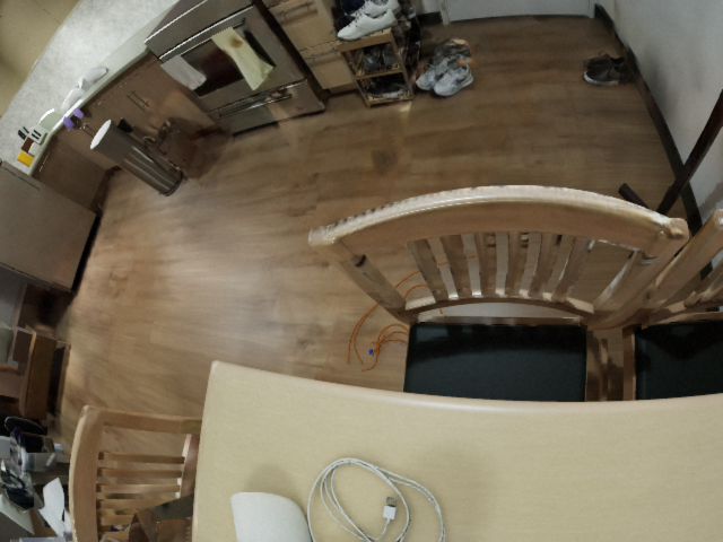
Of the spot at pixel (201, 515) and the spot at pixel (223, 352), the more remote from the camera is the spot at pixel (223, 352).
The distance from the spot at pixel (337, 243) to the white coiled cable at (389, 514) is 350 mm.
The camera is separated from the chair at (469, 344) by 690 mm.
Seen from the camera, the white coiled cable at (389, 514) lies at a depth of 363 mm.
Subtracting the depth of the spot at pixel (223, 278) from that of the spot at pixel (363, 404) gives -1238 mm.
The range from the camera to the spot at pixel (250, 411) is 495 mm.
